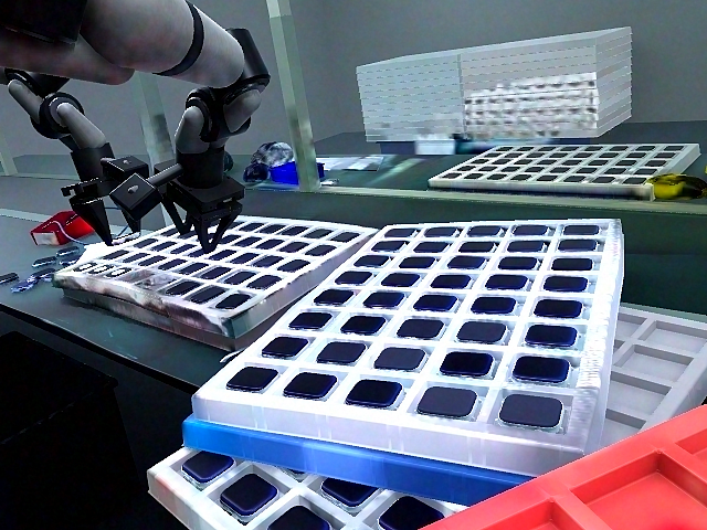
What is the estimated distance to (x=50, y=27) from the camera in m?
0.343

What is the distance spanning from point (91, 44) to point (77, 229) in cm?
117.1

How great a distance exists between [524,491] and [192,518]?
0.326 metres

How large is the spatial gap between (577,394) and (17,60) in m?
0.440

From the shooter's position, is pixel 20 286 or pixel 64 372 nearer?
pixel 20 286

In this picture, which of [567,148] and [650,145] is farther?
[567,148]

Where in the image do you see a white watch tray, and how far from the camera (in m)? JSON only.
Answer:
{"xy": [211, 318], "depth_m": 0.774}

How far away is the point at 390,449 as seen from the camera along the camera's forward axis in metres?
0.460

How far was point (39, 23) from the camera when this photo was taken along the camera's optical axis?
0.337 meters

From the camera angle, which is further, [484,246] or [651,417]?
[484,246]

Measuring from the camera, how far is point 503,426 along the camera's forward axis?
0.429 m

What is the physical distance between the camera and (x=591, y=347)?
50.5 centimetres

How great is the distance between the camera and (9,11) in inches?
12.80

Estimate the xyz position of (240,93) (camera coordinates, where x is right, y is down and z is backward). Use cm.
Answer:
(-11.5, -17.4, -60.9)

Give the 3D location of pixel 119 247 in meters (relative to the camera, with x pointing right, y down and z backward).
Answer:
(-0.441, -0.032, -1.134)

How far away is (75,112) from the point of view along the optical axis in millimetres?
829

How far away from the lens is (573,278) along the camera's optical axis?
631 mm

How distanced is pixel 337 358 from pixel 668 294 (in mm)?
441

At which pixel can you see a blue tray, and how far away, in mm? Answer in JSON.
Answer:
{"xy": [436, 479], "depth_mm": 440}
